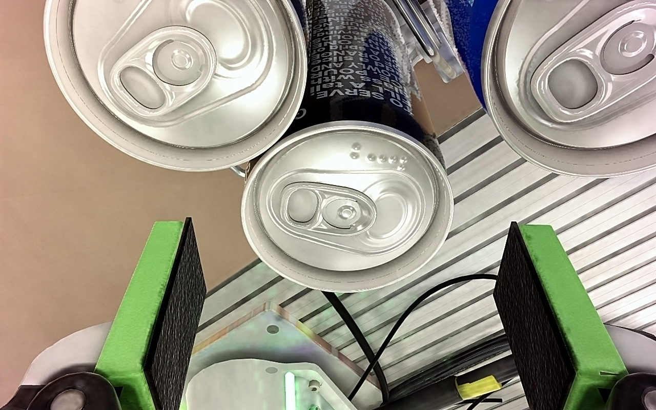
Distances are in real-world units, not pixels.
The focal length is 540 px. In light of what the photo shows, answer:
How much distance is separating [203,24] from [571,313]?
86 mm

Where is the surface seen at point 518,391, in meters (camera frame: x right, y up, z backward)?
(0.223, -0.219, -0.627)

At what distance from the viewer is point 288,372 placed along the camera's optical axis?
547mm

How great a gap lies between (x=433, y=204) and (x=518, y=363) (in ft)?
0.141

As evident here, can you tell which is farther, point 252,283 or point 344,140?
point 252,283

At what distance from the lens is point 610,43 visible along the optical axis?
3.57 inches

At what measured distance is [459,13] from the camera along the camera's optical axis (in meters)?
0.103

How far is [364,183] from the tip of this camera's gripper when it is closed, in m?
0.015

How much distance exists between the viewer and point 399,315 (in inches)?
21.64

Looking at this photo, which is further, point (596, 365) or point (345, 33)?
point (345, 33)

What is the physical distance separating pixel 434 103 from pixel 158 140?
0.161 metres

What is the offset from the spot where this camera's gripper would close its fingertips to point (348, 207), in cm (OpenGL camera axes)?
(0.0, 0.7, -0.9)

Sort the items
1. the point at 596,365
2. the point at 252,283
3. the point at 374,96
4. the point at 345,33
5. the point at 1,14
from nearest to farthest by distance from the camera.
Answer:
the point at 596,365 → the point at 374,96 → the point at 345,33 → the point at 1,14 → the point at 252,283

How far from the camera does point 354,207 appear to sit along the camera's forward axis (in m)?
0.131

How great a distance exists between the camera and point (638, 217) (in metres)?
0.473

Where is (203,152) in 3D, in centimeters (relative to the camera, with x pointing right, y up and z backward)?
(-2.9, 1.2, -12.5)

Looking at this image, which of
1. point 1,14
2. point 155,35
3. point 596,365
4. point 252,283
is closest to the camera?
point 596,365

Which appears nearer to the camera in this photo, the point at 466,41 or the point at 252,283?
the point at 466,41

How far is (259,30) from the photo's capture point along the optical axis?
10.7cm

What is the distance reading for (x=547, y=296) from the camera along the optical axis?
3.68 inches

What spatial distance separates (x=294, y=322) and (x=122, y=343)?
1.538ft

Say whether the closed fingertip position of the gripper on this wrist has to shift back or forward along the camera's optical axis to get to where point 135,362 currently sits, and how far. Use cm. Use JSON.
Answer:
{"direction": "back", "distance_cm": 4.0}

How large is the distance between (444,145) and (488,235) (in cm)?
10.7

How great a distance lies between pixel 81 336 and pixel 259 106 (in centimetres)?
5.8

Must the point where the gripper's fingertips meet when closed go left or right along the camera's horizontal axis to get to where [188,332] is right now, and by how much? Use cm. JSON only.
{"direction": "left", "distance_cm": 3.2}

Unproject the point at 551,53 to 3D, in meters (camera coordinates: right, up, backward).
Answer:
(0.038, 0.026, -0.092)

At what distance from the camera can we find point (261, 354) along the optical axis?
567 mm
